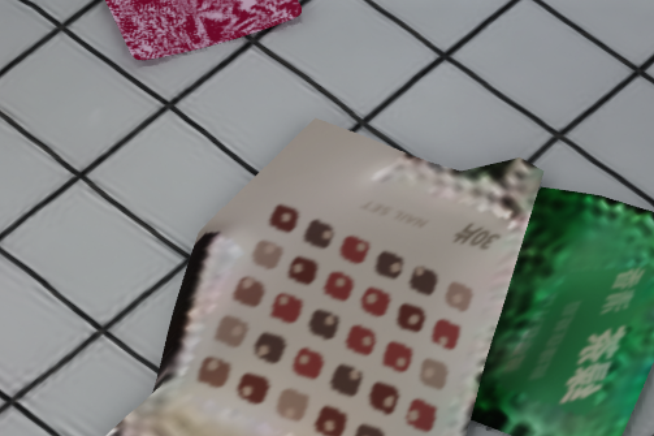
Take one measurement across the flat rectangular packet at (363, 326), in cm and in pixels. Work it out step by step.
Actual size: about 9.6 cm
Edges: (187, 266), (483, 367)
Size in pixels = sqrt((483 - 187)^2 + (367 - 266)^2) = 313 px
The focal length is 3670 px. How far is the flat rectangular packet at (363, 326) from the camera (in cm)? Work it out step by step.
Distance from the camera = focal length * actual size / size in pixels = 3670 * 9.6 / 313 = 112.6 cm
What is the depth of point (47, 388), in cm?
109.6
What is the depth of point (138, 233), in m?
1.129
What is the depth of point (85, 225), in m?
1.131
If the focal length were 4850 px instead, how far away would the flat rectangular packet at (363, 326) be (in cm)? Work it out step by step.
Distance from the camera = focal length * actual size / size in pixels = 4850 * 9.6 / 313 = 148.8 cm
